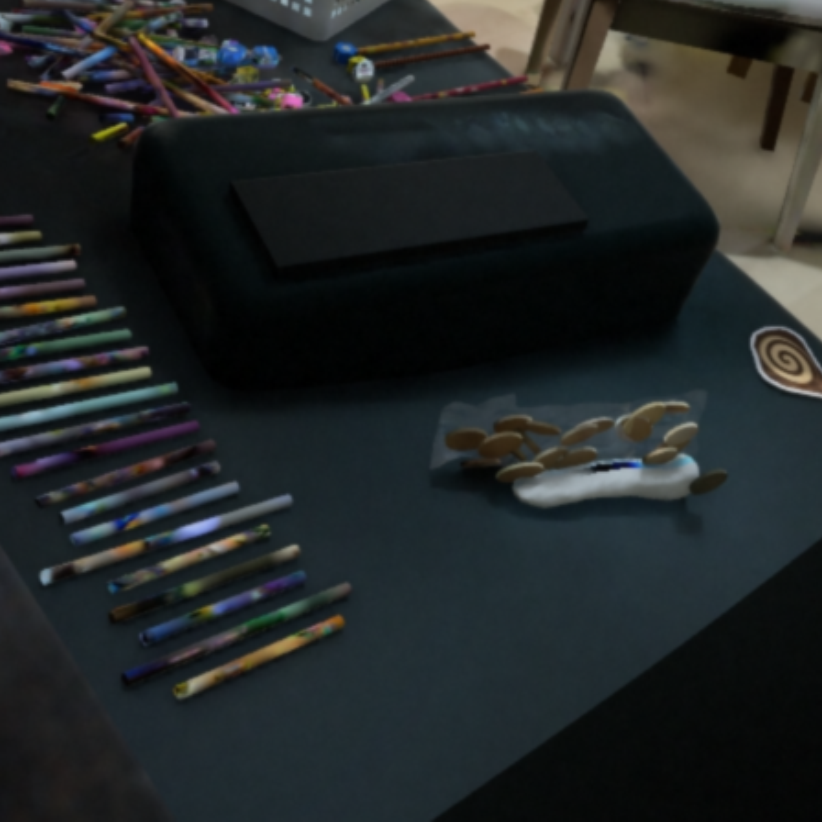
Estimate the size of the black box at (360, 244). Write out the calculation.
Actual size ≈ 46.6 cm
Edges: (146, 259), (719, 219)
Apparent size = √((719 − 146)² + (259 − 219)²) = 574 px
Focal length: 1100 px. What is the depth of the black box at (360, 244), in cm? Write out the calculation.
Depth = focal length × actual size / apparent size = 1100 × 46.6 / 574 = 89.3 cm
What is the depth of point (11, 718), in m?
0.32
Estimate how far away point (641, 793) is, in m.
0.68
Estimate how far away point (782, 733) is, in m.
0.77
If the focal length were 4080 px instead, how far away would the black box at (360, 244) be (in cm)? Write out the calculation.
Depth = focal length × actual size / apparent size = 4080 × 46.6 / 574 = 331.2 cm
